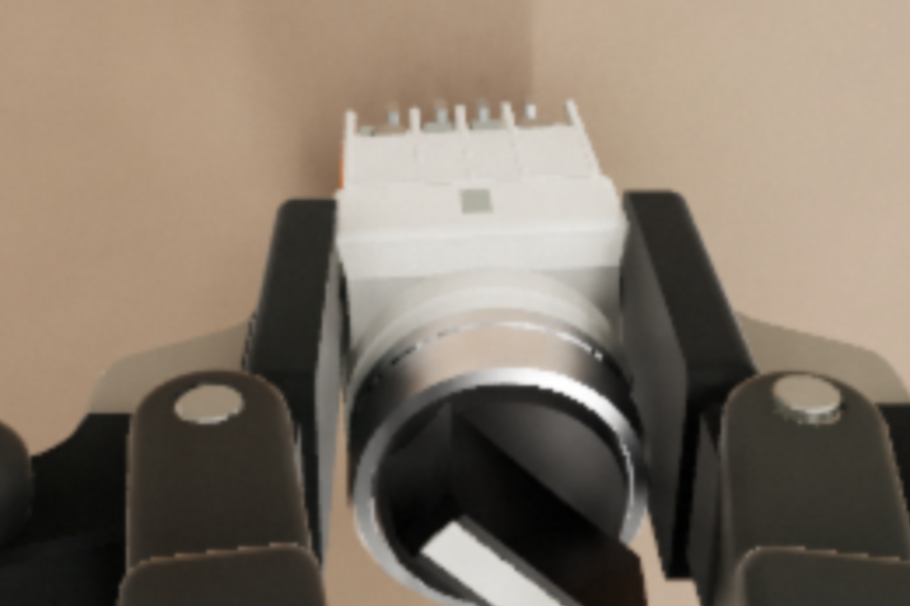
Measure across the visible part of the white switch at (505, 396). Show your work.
True size ≈ 2.9 cm
Edges: (343, 405), (633, 389)
Size in the image = sqrt((633 - 343)^2 + (405 - 389)^2) = 290 px
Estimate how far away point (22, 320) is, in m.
0.209
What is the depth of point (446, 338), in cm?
12.6
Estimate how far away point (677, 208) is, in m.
0.137
